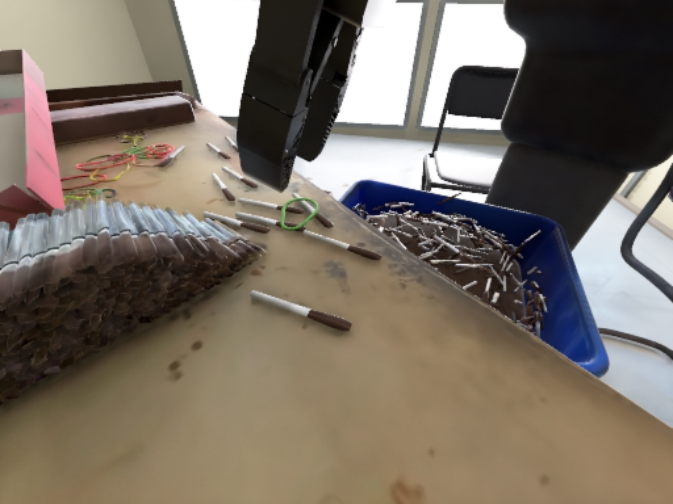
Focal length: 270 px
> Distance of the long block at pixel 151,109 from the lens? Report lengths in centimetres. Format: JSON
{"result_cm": 41.7}
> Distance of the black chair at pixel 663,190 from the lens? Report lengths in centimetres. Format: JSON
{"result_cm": 78.8}
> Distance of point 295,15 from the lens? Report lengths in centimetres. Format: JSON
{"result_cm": 10.9}
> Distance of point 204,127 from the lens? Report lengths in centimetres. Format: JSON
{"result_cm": 44.1}
